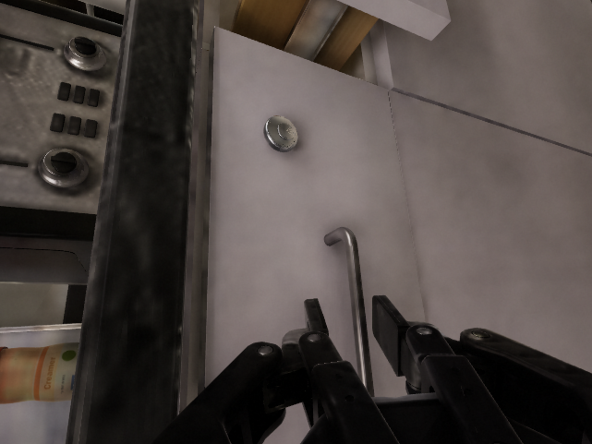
Please report the distance between the lens and the point at (453, 201).
[a] 29 centimetres
[b] 54 centimetres
[c] 16 centimetres
[d] 8 centimetres
Answer:
[a]
The point at (229, 246) is how far from the camera?
[a] 83 centimetres
[b] 175 centimetres
[c] 39 centimetres
[d] 19 centimetres
Answer:
[d]
What's the distance to the point at (465, 236) from the camera position?
[a] 17 centimetres
[b] 28 centimetres
Answer:
[b]
Who is nearer to the camera, the point at (393, 174) or the point at (368, 280)?
[a] the point at (368, 280)
[b] the point at (393, 174)
Answer:
[a]
What's the range from the camera to the point at (337, 61)?
[a] 31 centimetres
[b] 19 centimetres
Answer:
[a]
What's the range from the camera to the point at (332, 26)?
[a] 27 centimetres
[b] 17 centimetres
Answer:
[a]
